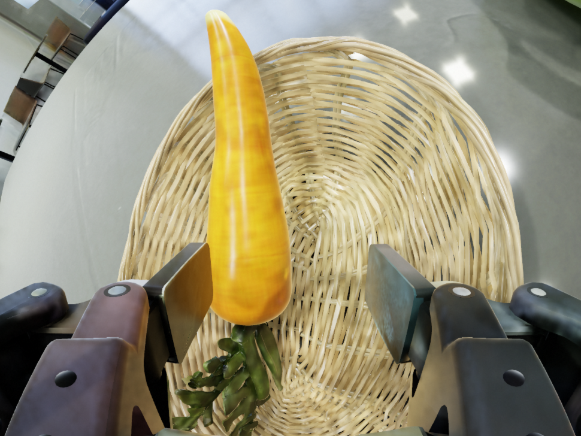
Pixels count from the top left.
Ranking the carrot located at x=251, y=273 and the spot at pixel x=145, y=263 by depth, the farther comes out as the spot at pixel x=145, y=263.
Between the spot at pixel x=323, y=192 and the spot at pixel x=209, y=51, the more distant from the lens is the spot at pixel x=209, y=51.
The spot at pixel x=516, y=160 is at a depth of 10.8 centimeters.
Judging by eye, the spot at pixel x=363, y=82 is 10.2 centimeters from the camera.
In the real scene, the wicker basket located at x=339, y=403 and the carrot located at x=251, y=273 are separated by 7.9 centimeters, point to point.
The nearer to the camera, of the spot at pixel x=469, y=356 and the spot at pixel x=368, y=96, is the spot at pixel x=469, y=356.
The direct distance between the spot at pixel x=516, y=160 and the spot at pixel x=469, y=356 works out to 13.6 centimeters.
From the lens, the wicker basket located at x=339, y=403 is about 11.1 centimeters away.
